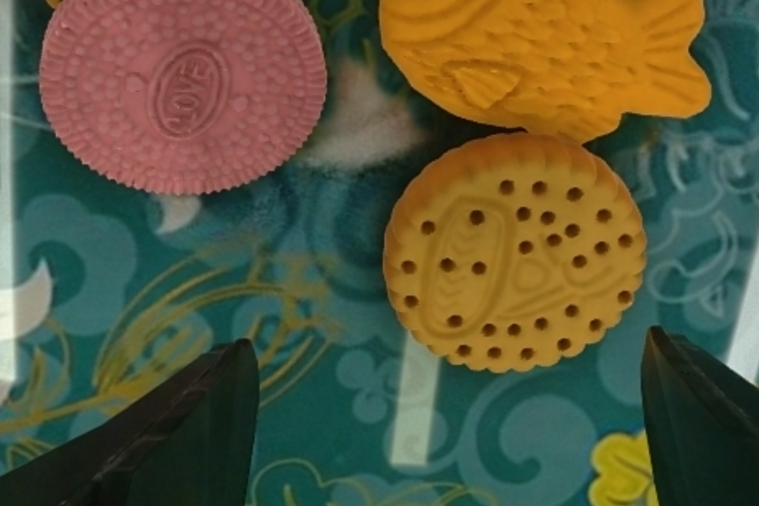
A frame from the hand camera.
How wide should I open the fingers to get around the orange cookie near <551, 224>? 0.047 m.
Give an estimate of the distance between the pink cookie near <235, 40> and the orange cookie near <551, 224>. 0.063 m.
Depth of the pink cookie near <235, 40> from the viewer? 0.150 m.
